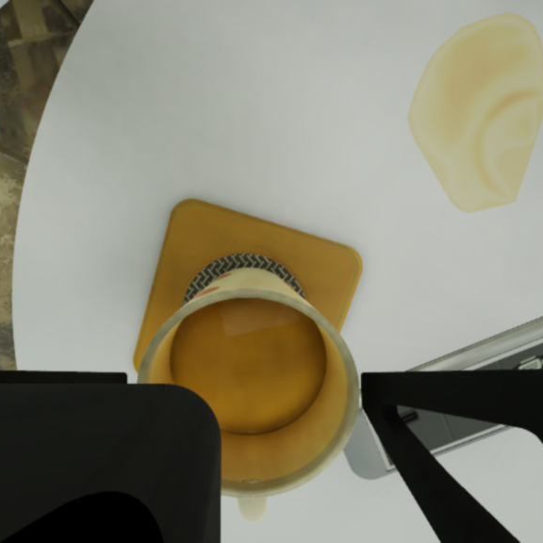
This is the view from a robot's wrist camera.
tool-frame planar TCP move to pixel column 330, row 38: 6 centimetres right and 22 centimetres up
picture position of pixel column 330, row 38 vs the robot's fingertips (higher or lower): higher
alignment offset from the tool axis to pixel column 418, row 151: 13 centimetres right and 14 centimetres up
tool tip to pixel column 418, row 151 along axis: 6 centimetres
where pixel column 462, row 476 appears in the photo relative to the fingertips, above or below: below
